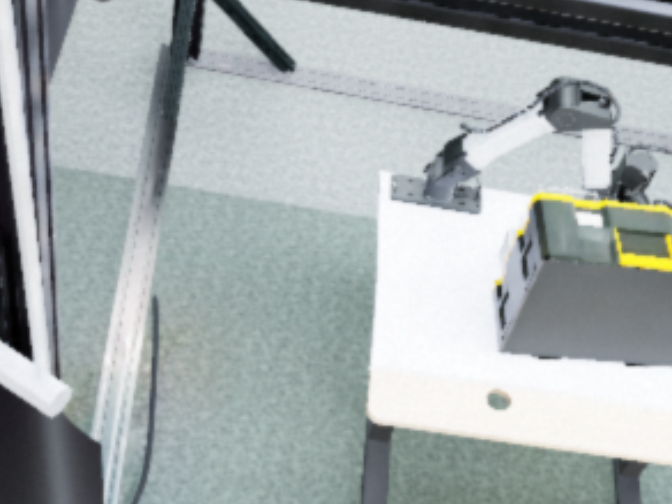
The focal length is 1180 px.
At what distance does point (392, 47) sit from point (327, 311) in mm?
1060

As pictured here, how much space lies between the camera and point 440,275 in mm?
2390

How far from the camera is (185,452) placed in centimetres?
269.3

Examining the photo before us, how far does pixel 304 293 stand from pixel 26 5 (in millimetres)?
2270

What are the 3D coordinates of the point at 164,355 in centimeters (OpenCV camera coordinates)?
(-40.6, 24.8, 284.9)

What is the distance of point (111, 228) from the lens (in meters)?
3.065

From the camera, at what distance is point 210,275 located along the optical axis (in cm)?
302.3

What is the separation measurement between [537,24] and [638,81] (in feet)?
10.457

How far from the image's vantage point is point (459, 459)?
2792 millimetres

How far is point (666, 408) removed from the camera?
2.271 meters

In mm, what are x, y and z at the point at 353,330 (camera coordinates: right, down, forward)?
(44, 198, 2984)

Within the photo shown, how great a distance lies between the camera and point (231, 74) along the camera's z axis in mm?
3494

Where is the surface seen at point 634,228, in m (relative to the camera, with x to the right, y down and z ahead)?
(0.541, -0.042, 2.116)

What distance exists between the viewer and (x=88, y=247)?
3017 mm

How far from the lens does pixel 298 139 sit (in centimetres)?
337.5

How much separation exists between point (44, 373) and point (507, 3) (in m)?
0.378

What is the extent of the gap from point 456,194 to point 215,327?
756 millimetres
